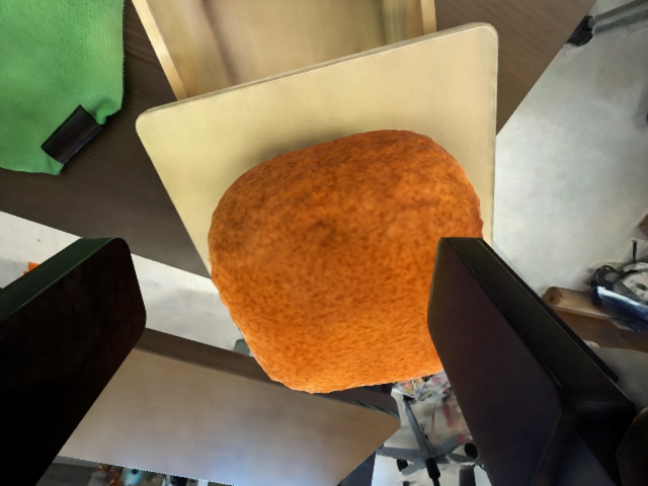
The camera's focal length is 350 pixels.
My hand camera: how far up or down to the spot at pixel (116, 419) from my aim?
170 millimetres down
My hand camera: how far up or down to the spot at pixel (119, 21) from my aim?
67 millimetres up
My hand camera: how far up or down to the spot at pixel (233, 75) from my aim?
37 millimetres up
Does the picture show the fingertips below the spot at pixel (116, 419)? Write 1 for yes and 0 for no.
0
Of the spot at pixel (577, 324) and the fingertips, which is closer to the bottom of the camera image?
the spot at pixel (577, 324)
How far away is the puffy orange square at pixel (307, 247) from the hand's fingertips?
28 millimetres
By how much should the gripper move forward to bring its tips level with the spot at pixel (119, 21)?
187 millimetres
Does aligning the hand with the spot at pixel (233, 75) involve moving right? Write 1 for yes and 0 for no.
0
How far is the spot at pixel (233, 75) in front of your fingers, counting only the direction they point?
185 millimetres
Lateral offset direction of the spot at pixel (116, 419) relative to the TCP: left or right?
left
